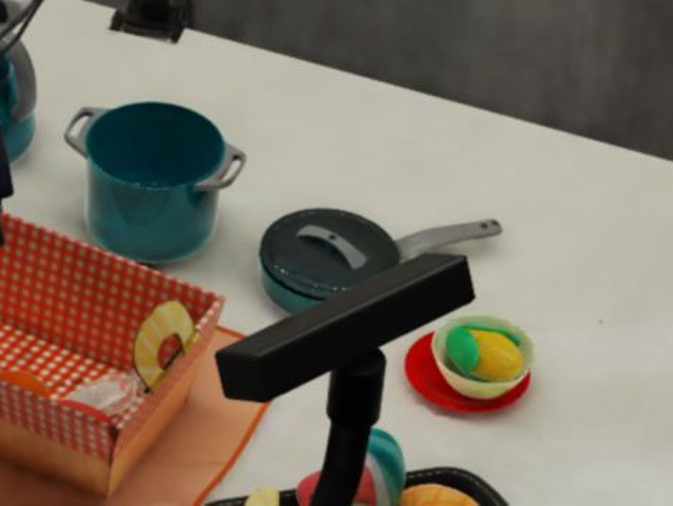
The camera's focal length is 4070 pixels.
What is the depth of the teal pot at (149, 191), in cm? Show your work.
True size ≈ 13.7 cm
Edge pixels: (155, 101), (155, 261)
Apparent size = 261 - 101 = 160 px
Distance = focal length * true size / apparent size = 4070 * 13.7 / 160 = 348.5 cm
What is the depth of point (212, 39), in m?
3.542
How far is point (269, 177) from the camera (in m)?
3.399
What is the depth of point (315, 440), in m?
3.148
